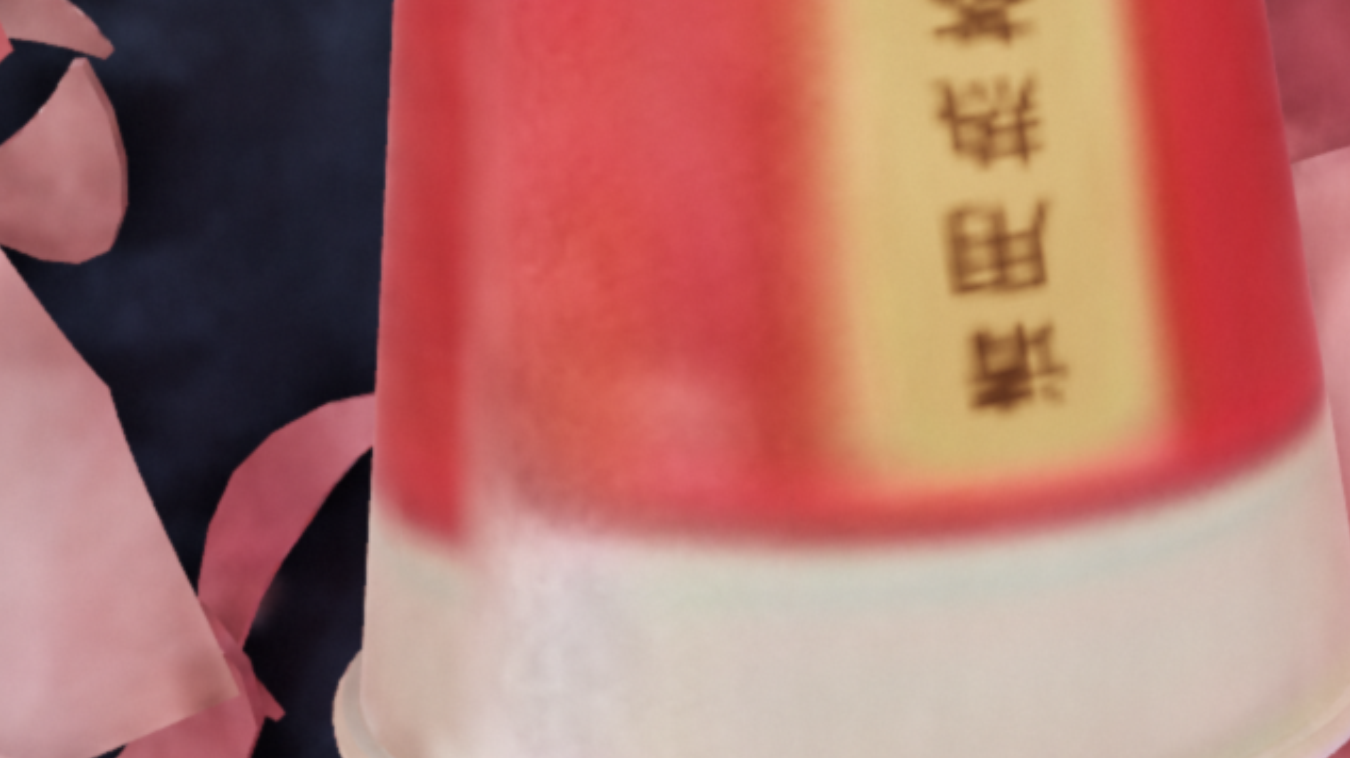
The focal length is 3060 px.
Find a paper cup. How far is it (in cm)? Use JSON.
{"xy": [984, 539], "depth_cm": 19.3}
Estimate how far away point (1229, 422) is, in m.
0.203
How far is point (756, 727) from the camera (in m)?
0.193
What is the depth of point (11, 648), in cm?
24.1
